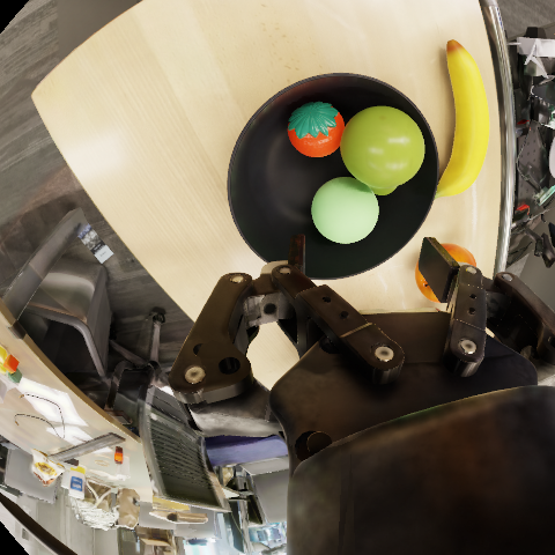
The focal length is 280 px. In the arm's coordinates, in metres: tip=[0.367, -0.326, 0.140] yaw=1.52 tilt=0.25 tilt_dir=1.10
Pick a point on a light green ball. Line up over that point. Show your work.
Light green ball: pixel (338, 220)
Spot straight below the gripper: (325, 200)
Offset right in the picture ≈ 0.007 m
Offset up in the picture ≈ -0.013 m
Picture right, in the arm's axes = (cos(yaw), sin(yaw)) = (cos(1.52), sin(1.52)) = (0.051, 0.999)
Picture up, in the arm's axes = (-sin(yaw), cos(yaw)) = (-0.999, 0.051)
Move = offset right * picture right + offset up * picture up = 0.007 * (0.051, 0.999) + (-0.013) * (-0.999, 0.051) = (0.013, 0.006) m
New position = tip + move = (0.367, -0.326) + (0.013, 0.006) = (0.380, -0.320) m
Distance to move = sqrt(0.013^2 + 0.006^2) = 0.014 m
Already lined up (within 0.02 m)? 0.014 < 0.02, so yes
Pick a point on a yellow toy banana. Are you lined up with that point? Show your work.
Yellow toy banana: pixel (456, 171)
Spot straight below the gripper: (325, 200)
Offset right in the picture ≈ 0.152 m
Offset up in the picture ≈ 0.021 m
Picture right, in the arm's axes = (cos(yaw), sin(yaw)) = (cos(1.52), sin(1.52)) = (0.051, 0.999)
Picture up, in the arm's axes = (-sin(yaw), cos(yaw)) = (-0.999, 0.051)
Move = offset right * picture right + offset up * picture up = 0.152 * (0.051, 0.999) + 0.021 * (-0.999, 0.051) = (-0.013, 0.153) m
New position = tip + move = (0.367, -0.326) + (-0.013, 0.153) = (0.354, -0.173) m
Distance to move = sqrt((-0.013)^2 + 0.153^2) = 0.154 m
Lined up (within 0.02 m)? 0.154 >= 0.02, so no
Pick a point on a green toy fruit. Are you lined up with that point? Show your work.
Green toy fruit: pixel (384, 155)
Spot straight below the gripper: (325, 200)
Offset right in the picture ≈ 0.029 m
Offset up in the picture ≈ 0.047 m
Picture right, in the arm's axes = (cos(yaw), sin(yaw)) = (cos(1.52), sin(1.52)) = (0.051, 0.999)
Picture up, in the arm's axes = (-sin(yaw), cos(yaw)) = (-0.999, 0.051)
Move = offset right * picture right + offset up * picture up = 0.029 * (0.051, 0.999) + 0.047 * (-0.999, 0.051) = (-0.045, 0.031) m
New position = tip + move = (0.367, -0.326) + (-0.045, 0.031) = (0.322, -0.295) m
Distance to move = sqrt((-0.045)^2 + 0.031^2) = 0.055 m
Lined up (within 0.02 m)? 0.055 >= 0.02, so no
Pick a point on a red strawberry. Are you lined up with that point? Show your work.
Red strawberry: pixel (324, 127)
Spot straight below the gripper: (325, 200)
Offset right in the picture ≈ -0.005 m
Offset up in the picture ≈ 0.061 m
Picture right, in the arm's axes = (cos(yaw), sin(yaw)) = (cos(1.52), sin(1.52)) = (0.051, 0.999)
Picture up, in the arm's axes = (-sin(yaw), cos(yaw)) = (-0.999, 0.051)
Move = offset right * picture right + offset up * picture up = -0.005 * (0.051, 0.999) + 0.061 * (-0.999, 0.051) = (-0.061, -0.002) m
New position = tip + move = (0.367, -0.326) + (-0.061, -0.002) = (0.306, -0.328) m
Distance to move = sqrt((-0.061)^2 + (-0.002)^2) = 0.061 m
Lined up (within 0.02 m)? 0.061 >= 0.02, so no
